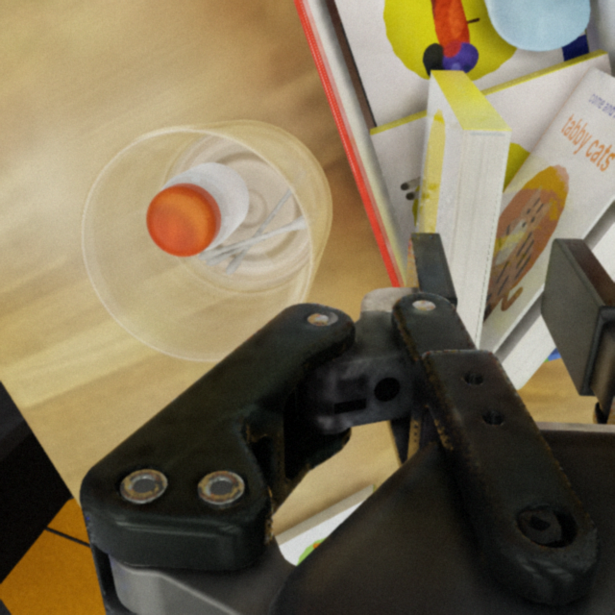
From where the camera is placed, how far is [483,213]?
188 millimetres

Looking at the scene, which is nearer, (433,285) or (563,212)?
(433,285)

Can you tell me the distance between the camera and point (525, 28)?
0.255m

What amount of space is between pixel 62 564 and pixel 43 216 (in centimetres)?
120.8

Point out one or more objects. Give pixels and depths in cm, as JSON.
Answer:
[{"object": "cotton swab", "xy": [209, 253], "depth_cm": 33.1}]

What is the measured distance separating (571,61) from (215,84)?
0.158 m

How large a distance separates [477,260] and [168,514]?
0.452ft

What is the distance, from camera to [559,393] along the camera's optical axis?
0.345m

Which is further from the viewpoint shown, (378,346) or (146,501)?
(378,346)

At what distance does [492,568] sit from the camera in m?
0.073

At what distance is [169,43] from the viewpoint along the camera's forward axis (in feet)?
1.038

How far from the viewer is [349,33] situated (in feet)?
0.869

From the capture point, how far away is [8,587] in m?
1.398

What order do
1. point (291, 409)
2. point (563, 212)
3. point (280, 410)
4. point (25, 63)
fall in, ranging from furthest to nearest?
point (25, 63) → point (563, 212) → point (291, 409) → point (280, 410)

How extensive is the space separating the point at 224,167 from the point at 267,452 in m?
0.228

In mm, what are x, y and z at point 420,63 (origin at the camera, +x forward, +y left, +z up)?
(270, -46, 98)

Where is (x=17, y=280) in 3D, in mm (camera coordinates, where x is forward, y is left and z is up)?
(367, 159, 15)

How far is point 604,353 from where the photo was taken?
0.428 ft
